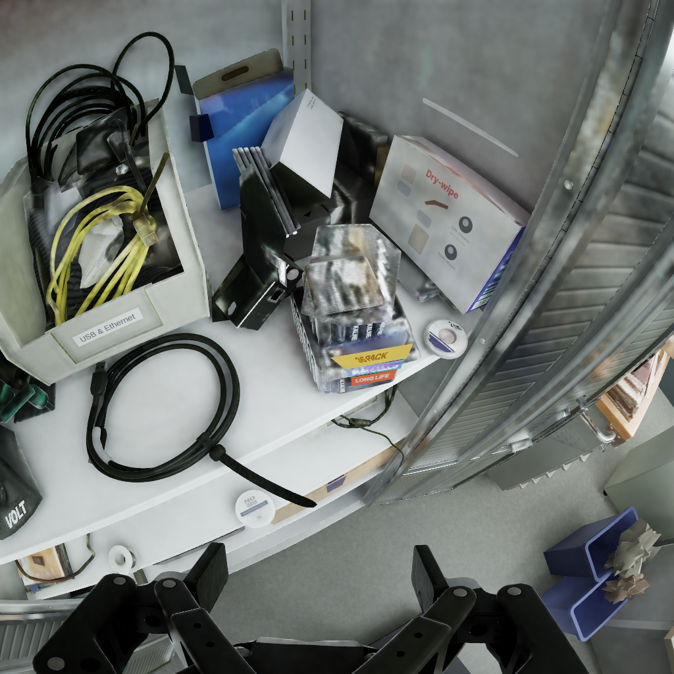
> Of the black coiled cable at pixel (x=99, y=455) and point (x=402, y=601), which sits deeper in the scene?
point (x=402, y=601)
> Of point (x=364, y=605) and the white box at pixel (x=463, y=244), which sits deeper in the scene?
point (x=364, y=605)
> Of point (x=325, y=324) and point (x=143, y=78), which sits deeper in the scene?
point (x=143, y=78)
> Of point (x=595, y=370) and point (x=421, y=641), which sits deeper in the scene?
point (x=595, y=370)
> In the actual world, the black coiled cable at pixel (x=99, y=455) is how far from the white box at pixel (x=463, y=244)? Answer in meters. No need to be exact. Leave out the unit.
0.35
> How far is point (x=571, y=450) from me, looking through this camera? Answer in meters. No need to be exact. Leave out the unit.
0.85
